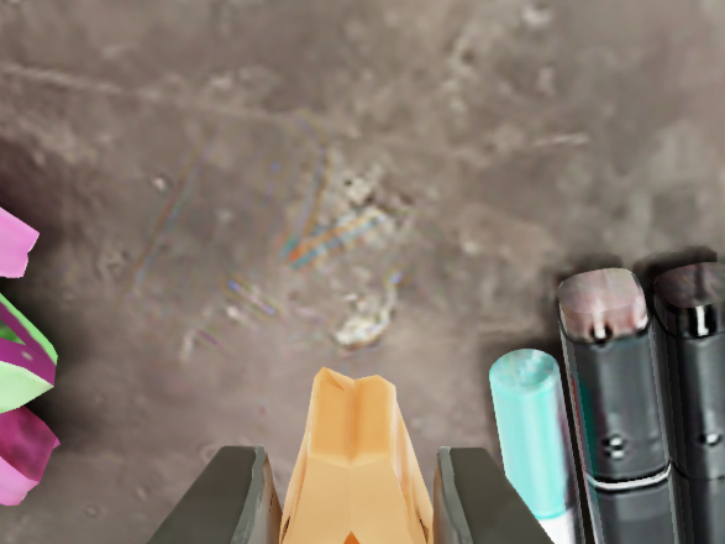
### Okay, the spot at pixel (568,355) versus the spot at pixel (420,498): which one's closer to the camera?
The spot at pixel (420,498).

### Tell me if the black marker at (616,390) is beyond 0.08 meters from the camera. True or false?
True.

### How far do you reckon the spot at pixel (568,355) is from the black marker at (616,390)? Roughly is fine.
Approximately 0.01 meters.

